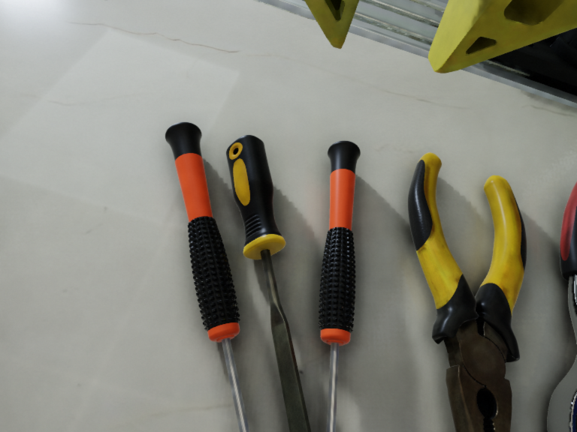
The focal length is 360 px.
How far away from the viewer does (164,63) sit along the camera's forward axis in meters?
0.201

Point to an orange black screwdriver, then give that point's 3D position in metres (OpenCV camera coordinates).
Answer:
(342, 268), at (0.021, 0.021, 0.139)

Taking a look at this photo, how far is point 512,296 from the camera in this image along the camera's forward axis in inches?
5.89

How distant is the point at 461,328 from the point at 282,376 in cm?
7.3

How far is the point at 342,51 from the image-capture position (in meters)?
0.244

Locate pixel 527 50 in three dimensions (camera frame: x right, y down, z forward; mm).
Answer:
(178, -123, 265)

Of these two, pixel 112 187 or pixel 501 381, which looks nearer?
pixel 501 381

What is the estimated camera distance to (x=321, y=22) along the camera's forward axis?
3.80 inches

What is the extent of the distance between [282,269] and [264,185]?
0.036 metres

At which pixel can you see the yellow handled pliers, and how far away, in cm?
[468, 323], 14.1 cm

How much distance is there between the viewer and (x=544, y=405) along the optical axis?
0.142 meters

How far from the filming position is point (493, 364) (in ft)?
0.439

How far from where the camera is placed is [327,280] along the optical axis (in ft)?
0.457

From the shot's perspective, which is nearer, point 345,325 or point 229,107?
point 345,325

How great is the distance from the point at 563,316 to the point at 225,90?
20.5 centimetres

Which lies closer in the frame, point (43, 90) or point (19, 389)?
point (19, 389)

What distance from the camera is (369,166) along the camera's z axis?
0.192m

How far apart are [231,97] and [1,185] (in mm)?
113

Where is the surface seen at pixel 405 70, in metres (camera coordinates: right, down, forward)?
(0.081, -0.102, 0.248)
